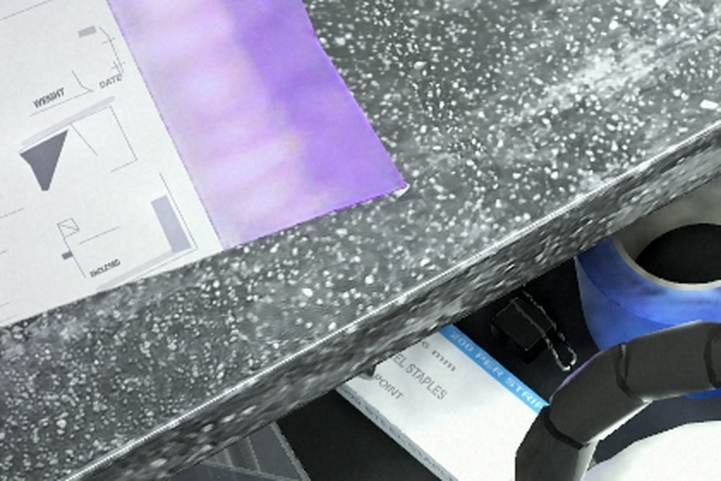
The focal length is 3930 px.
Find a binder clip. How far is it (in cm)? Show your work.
Pixel: (534, 325)
Edge pixels: (516, 357), (554, 319)
Span in pixels = √((554 − 516)² + (357 − 319)²) = 54 px
True span ≈ 2.5 cm
Distance = focal length × true span ÷ span in pixels = 3930 × 2.5 ÷ 54 = 181.9 cm
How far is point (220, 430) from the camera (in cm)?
138.8
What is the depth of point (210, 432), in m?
1.39
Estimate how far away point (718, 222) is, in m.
1.82
